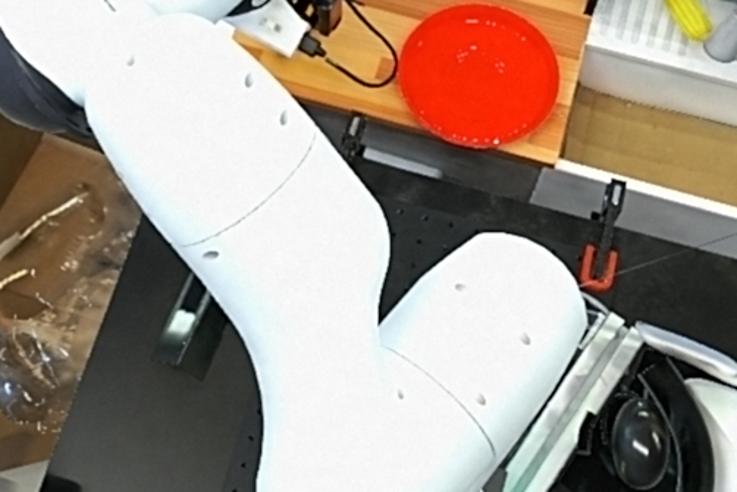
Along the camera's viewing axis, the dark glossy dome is 1.2 m out.
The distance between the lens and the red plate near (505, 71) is 1.6 m.
